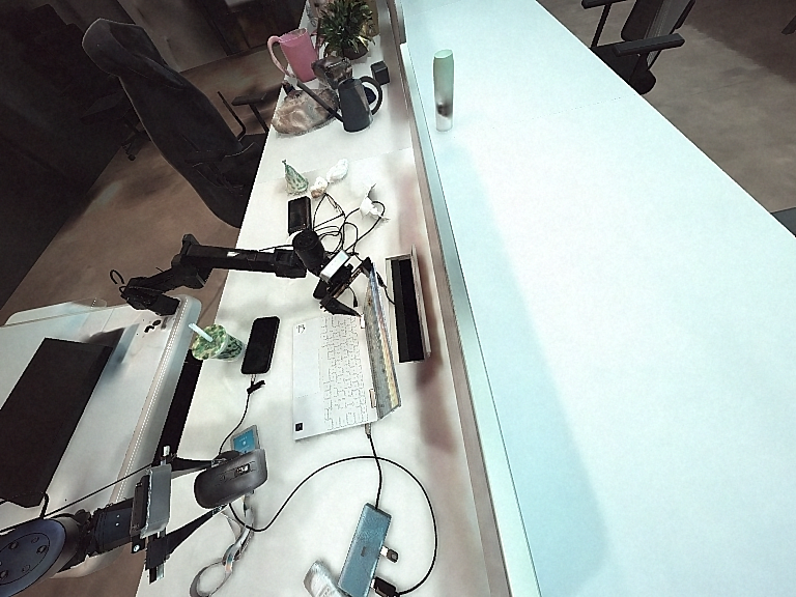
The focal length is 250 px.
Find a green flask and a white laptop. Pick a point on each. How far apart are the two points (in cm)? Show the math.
Green flask: at (447, 58), depth ≈ 81.2 cm
White laptop: at (344, 388), depth ≈ 60.3 cm
Difference in the image plane ≈ 104.8 cm
Depth difference = 81.2 − 60.3 = 20.9 cm
Total distance = √(difference in the image plane² + depth difference²) = √(104.8² + 20.9²) = 106.9 cm
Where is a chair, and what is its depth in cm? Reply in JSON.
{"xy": [242, 162], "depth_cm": 162.8}
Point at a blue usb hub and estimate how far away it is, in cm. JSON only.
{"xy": [375, 533], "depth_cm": 46.3}
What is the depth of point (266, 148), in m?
1.21
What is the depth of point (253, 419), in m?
0.62
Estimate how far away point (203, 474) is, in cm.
42.0
